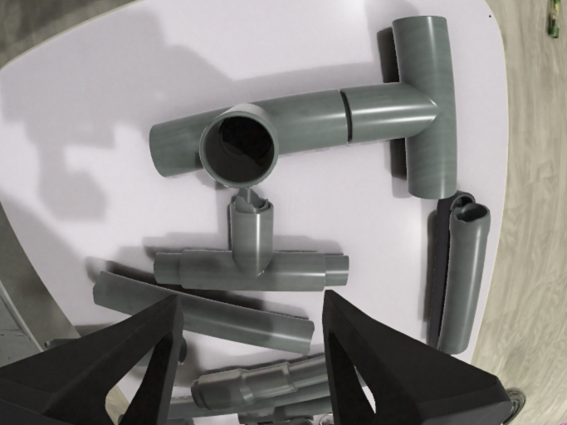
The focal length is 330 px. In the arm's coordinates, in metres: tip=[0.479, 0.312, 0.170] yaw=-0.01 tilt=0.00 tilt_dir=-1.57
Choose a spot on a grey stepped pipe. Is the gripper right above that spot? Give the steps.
Grey stepped pipe: pixel (226, 389)
Spot straight below the gripper: (258, 225)
Gap right in the image ~ -0.031 m
Gap up in the image ~ -0.150 m
Image right, in the arm's axes = (cos(yaw), sin(yaw)) = (cos(-0.01), sin(-0.01)) = (1.000, -0.010)
Image up, in the arm's axes = (-sin(yaw), cos(yaw)) = (0.010, 1.000)
Move = gap right * image right + gap up * image up = -0.031 * (1.000, -0.010) + (-0.150) * (0.010, 1.000) = (-0.033, -0.150) m
New position = tip + move = (0.479, 0.312) + (-0.033, -0.150) = (0.446, 0.162) m
Distance to move = sqrt((-0.033)**2 + (-0.150)**2) = 0.154 m
Lined up (within 0.02 m)? 0.154 >= 0.02, so no
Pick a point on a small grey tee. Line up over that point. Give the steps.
Small grey tee: pixel (211, 269)
Spot straight below the gripper: (258, 225)
Gap right in the image ~ -0.031 m
Gap up in the image ~ -0.031 m
Image right, in the arm's axes = (cos(yaw), sin(yaw)) = (cos(-0.01), sin(-0.01)) = (1.000, -0.010)
Image up, in the arm's axes = (-sin(yaw), cos(yaw)) = (0.010, 1.000)
Move = gap right * image right + gap up * image up = -0.031 * (1.000, -0.010) + (-0.031) * (0.010, 1.000) = (-0.031, -0.031) m
New position = tip + move = (0.479, 0.312) + (-0.031, -0.031) = (0.448, 0.281) m
Distance to move = sqrt((-0.031)**2 + (-0.031)**2) = 0.044 m
Lined up already (within 0.02 m)? 0.044 >= 0.02, so no
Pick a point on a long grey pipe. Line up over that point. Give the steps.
Long grey pipe: pixel (299, 331)
Spot straight below the gripper: (258, 225)
Gap right in the image ~ 0.027 m
Gap up in the image ~ -0.087 m
Image right, in the arm's axes = (cos(yaw), sin(yaw)) = (cos(-0.01), sin(-0.01)) = (1.000, -0.010)
Image up, in the arm's axes = (-sin(yaw), cos(yaw)) = (0.010, 1.000)
Move = gap right * image right + gap up * image up = 0.027 * (1.000, -0.010) + (-0.087) * (0.010, 1.000) = (0.026, -0.087) m
New position = tip + move = (0.479, 0.312) + (0.026, -0.087) = (0.505, 0.225) m
Distance to move = sqrt(0.026**2 + (-0.087)**2) = 0.091 m
Lined up already (within 0.02 m)? 0.091 >= 0.02, so no
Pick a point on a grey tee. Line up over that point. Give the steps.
Grey tee: pixel (428, 95)
Spot straight below the gripper: (258, 225)
Gap right in the image ~ 0.089 m
Gap up in the image ~ 0.077 m
Image right, in the arm's axes = (cos(yaw), sin(yaw)) = (cos(-0.01), sin(-0.01)) = (1.000, -0.010)
Image up, in the arm's axes = (-sin(yaw), cos(yaw)) = (0.010, 1.000)
Move = gap right * image right + gap up * image up = 0.089 * (1.000, -0.010) + 0.077 * (0.010, 1.000) = (0.090, 0.076) m
New position = tip + move = (0.479, 0.312) + (0.090, 0.076) = (0.569, 0.388) m
Distance to move = sqrt(0.090**2 + 0.076**2) = 0.118 m
Lined up already (within 0.02 m)? 0.118 >= 0.02, so no
